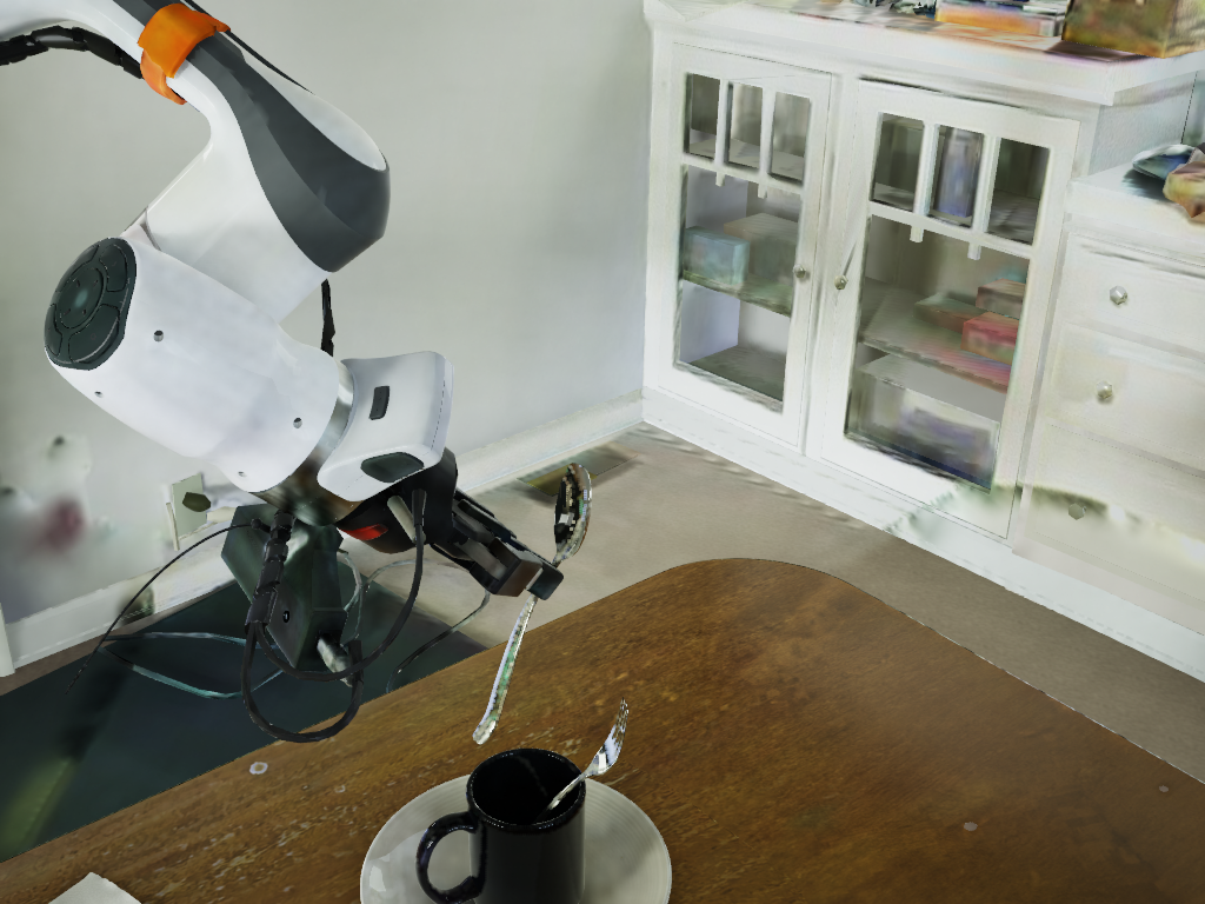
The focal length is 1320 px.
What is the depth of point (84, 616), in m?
2.567
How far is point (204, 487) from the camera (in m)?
2.677
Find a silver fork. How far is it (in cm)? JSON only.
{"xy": [606, 751], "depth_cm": 91.3}
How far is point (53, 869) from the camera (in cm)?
98.0
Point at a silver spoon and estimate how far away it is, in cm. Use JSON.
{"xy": [572, 506], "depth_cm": 87.7}
